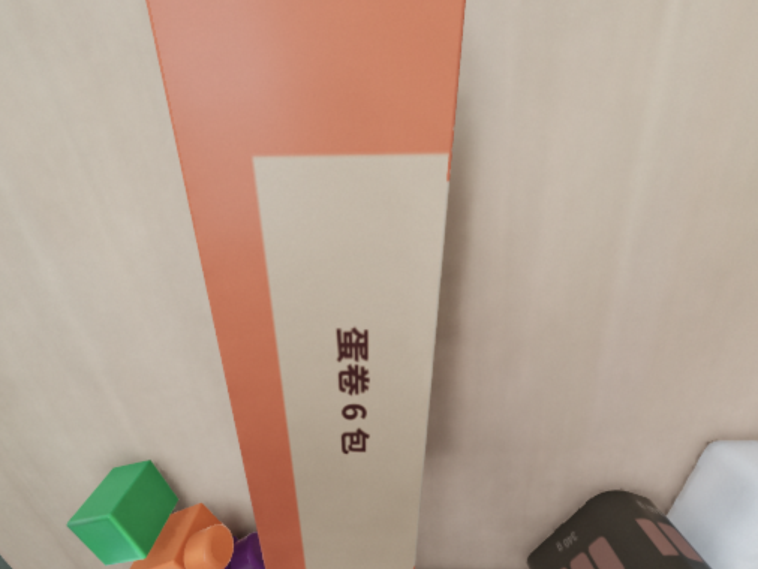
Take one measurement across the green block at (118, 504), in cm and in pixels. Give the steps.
True span ≈ 4.7 cm
Opposite edges: (97, 487), (157, 537)
Span in pixels = √((157 - 97)² + (537 - 487)²) = 78 px
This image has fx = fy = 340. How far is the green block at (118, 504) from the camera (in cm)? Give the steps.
Depth = focal length · true span / span in pixels = 340 · 4.7 / 78 = 20.5 cm
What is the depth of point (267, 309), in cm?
8.6
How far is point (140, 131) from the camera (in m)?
0.144
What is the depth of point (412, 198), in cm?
7.5
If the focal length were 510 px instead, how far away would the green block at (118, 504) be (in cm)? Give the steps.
Depth = focal length · true span / span in pixels = 510 · 4.7 / 78 = 30.7 cm
